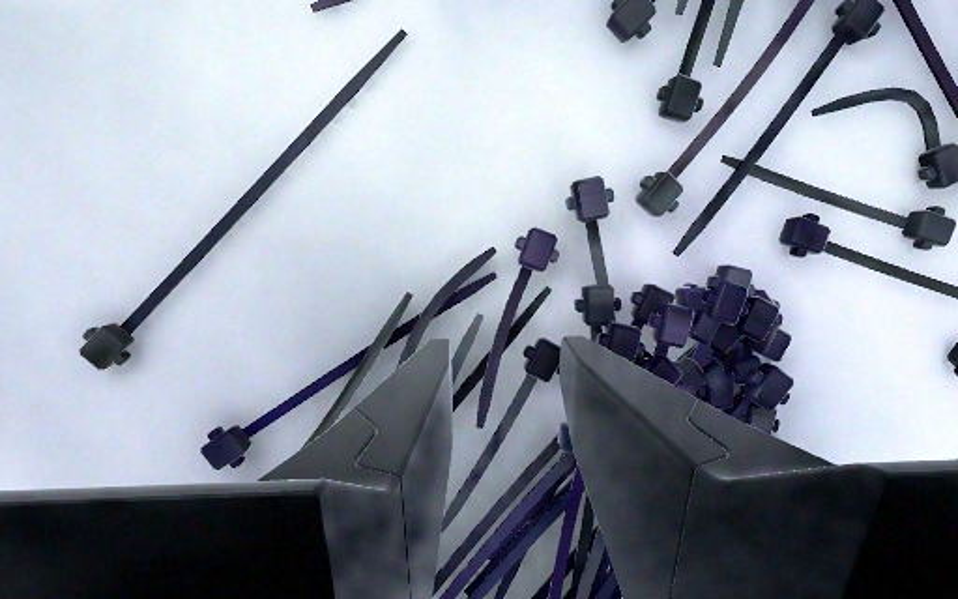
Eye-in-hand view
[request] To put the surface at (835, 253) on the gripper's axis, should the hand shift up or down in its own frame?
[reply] up
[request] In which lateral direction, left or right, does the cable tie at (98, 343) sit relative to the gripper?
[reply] left
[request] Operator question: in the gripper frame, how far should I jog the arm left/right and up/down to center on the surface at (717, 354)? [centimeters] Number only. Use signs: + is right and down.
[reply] 5.5, 1.1
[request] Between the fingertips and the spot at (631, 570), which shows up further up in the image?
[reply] The fingertips.
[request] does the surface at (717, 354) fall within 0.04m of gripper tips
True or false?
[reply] False.
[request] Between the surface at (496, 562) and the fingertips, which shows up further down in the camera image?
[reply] The surface at (496, 562).
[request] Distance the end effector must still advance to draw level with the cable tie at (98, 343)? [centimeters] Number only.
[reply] 2.0
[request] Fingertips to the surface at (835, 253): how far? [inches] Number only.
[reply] 3.6
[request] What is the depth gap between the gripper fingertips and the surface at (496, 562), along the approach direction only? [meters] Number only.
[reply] 0.005
